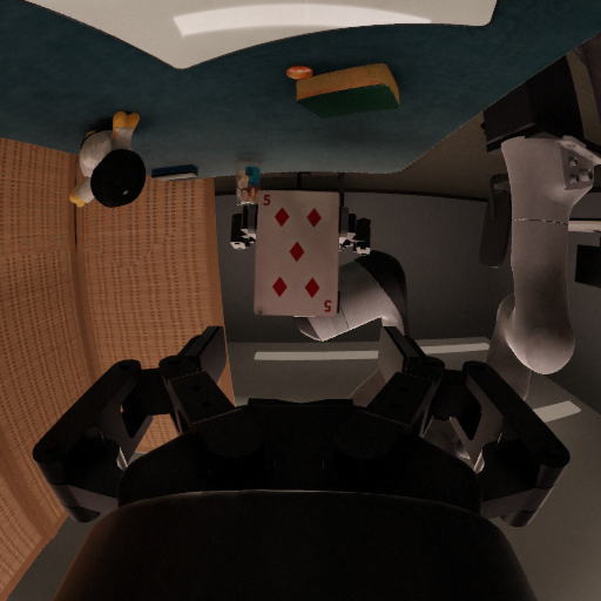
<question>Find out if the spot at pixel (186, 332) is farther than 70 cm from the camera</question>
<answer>Yes</answer>
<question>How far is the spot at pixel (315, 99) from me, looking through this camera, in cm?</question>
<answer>30.2 cm</answer>
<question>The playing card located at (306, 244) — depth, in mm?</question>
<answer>206 mm</answer>
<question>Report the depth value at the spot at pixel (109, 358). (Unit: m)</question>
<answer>0.949 m</answer>
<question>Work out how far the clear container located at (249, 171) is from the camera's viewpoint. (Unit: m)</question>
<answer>0.646 m</answer>
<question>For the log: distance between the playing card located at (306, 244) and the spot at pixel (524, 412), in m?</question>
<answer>0.165 m</answer>
